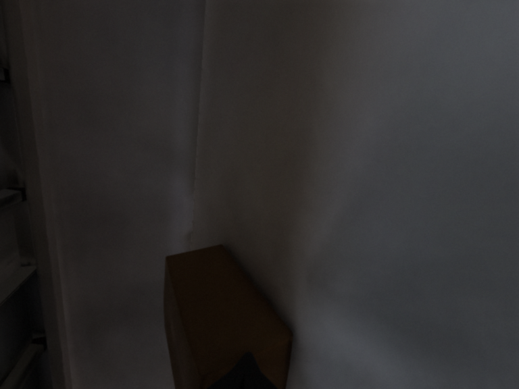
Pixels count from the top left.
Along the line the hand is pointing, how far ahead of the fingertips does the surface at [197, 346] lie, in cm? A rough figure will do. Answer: approx. 2 cm
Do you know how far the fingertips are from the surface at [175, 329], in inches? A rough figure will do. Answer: approx. 4 in
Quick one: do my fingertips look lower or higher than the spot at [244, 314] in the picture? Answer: lower
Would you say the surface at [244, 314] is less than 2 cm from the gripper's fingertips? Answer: nope
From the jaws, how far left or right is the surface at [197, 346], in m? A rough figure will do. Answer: 0.04 m left
